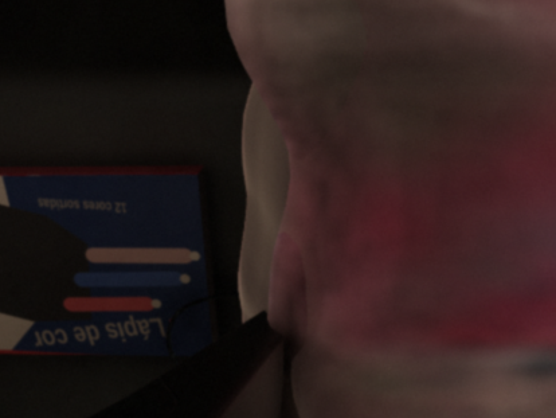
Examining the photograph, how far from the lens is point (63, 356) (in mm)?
303

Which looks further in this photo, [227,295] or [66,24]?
[227,295]

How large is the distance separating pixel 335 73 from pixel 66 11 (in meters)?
0.211

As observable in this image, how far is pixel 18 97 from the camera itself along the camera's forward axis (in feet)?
0.863

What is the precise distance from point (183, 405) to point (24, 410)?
283 millimetres

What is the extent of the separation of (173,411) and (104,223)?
20.5cm

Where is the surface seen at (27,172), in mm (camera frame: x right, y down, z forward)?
(-97, -14, 263)

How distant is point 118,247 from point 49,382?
9.0 centimetres

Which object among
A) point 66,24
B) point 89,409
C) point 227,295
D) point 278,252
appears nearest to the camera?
point 278,252

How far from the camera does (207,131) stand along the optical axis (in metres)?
0.259

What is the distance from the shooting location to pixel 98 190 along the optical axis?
0.259 m

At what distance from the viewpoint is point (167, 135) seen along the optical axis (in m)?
0.261

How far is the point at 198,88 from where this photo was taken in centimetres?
25.3

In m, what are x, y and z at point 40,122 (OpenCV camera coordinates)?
(-0.093, -0.033, 0.266)

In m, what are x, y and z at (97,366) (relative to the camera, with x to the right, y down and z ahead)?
(-0.084, 0.074, 0.303)

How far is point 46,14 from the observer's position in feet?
0.823

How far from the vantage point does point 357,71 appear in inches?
2.52

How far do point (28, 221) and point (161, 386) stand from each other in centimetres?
21.1

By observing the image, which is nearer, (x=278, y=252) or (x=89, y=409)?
(x=278, y=252)

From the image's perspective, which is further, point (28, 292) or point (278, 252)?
point (28, 292)

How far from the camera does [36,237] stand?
269mm

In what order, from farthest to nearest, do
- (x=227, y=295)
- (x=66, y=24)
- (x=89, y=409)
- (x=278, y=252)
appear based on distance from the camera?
1. (x=89, y=409)
2. (x=227, y=295)
3. (x=66, y=24)
4. (x=278, y=252)
